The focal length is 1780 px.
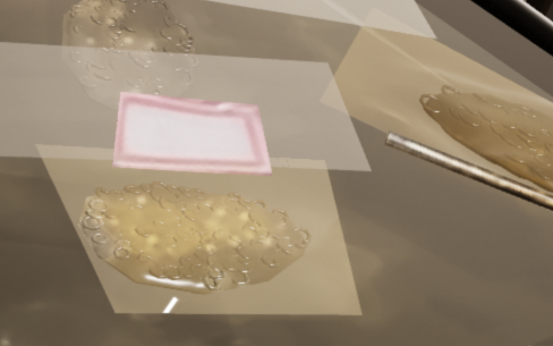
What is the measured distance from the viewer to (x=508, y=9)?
452mm

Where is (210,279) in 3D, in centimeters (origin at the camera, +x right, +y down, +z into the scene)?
(-1.1, 1.8, 29.2)

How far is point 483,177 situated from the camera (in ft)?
1.184

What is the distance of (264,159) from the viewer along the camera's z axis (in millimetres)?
315

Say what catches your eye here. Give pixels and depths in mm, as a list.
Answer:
- bag [434, 118]: 378 mm

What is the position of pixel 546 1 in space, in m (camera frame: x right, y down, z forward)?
(0.140, -0.088, 0.920)

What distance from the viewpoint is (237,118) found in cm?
32.5

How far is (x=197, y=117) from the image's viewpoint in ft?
1.055

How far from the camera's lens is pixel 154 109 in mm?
320

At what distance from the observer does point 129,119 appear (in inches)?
12.43

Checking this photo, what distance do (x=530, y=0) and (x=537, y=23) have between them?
484 millimetres

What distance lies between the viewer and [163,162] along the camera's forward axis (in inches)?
12.10
